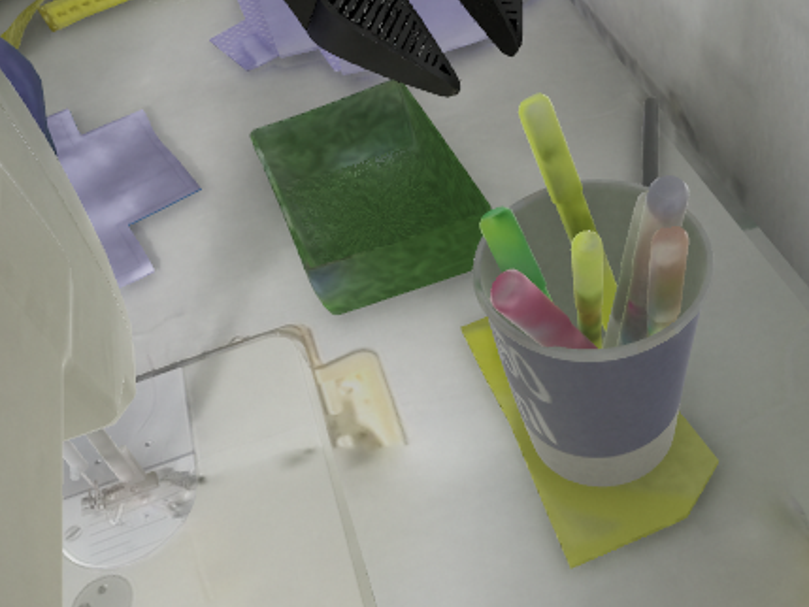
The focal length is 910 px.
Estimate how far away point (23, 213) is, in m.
0.258
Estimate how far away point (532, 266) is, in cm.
33.1
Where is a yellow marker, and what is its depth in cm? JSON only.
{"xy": [542, 125], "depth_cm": 31.9}
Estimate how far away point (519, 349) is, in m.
0.307
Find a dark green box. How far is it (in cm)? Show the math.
Location: (395, 236)
Opposite edges: (288, 230), (459, 160)
Size in pixels = √((459 − 288)² + (230 − 160)²) = 185 px
True size ≈ 9.3 cm
Depth = focal length × true size / size in pixels = 910 × 9.3 / 185 = 45.7 cm
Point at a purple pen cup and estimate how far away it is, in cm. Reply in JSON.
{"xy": [630, 430], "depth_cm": 33.4}
